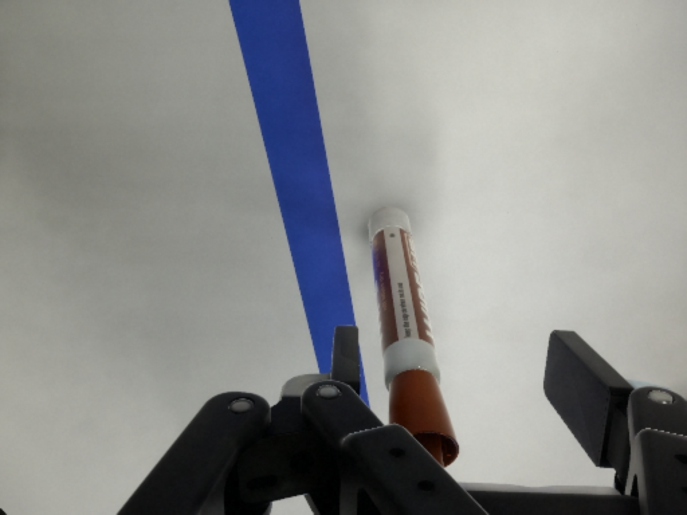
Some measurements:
Lining up with the point at [0, 382] — what's the left/right and up/down move for the gripper? Answer in a sentence.
Centering the claw on the point at [0, 382] means moving it 22.2 centimetres left and 7.0 centimetres down.
Is the point at [47, 311] to your left, gripper-wise?
yes
Determine, in the wrist camera frame, whether the TCP must shift up or down to point straight at the point at [522, 113]. Answer in a sentence.
For pointing at the point at [522, 113], the required shift in the wrist image is up.
